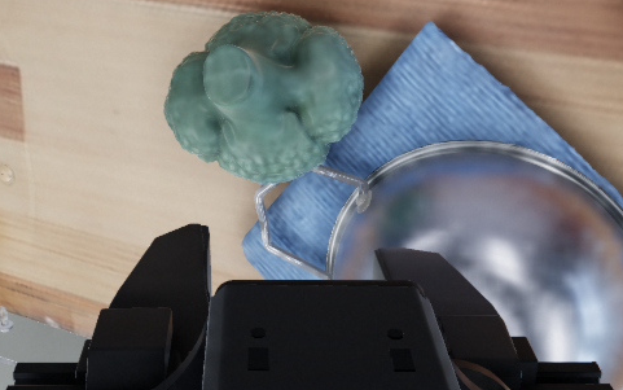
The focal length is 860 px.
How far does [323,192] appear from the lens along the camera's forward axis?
0.266 m

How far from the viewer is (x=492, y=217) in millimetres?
224

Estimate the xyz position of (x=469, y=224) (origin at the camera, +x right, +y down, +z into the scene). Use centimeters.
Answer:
(4.0, 0.8, 22.5)

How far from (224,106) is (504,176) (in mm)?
76

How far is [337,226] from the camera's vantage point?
0.267 meters

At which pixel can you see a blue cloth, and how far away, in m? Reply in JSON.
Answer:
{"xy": [459, 96], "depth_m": 0.238}

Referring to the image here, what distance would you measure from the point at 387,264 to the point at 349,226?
0.084 metres

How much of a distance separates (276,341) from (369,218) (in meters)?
0.146

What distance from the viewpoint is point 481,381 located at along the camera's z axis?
0.429 ft

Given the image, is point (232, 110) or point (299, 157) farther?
point (299, 157)

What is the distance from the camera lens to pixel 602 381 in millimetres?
230

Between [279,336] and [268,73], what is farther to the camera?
[268,73]

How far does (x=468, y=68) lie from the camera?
23.4 cm

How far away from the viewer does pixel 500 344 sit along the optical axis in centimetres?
14.2

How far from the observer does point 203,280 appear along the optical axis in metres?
0.160

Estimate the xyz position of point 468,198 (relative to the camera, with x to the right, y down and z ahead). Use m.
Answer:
(0.041, 0.001, 0.228)

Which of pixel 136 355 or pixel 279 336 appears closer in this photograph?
pixel 279 336

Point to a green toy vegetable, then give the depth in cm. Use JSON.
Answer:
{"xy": [271, 95], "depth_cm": 22.8}
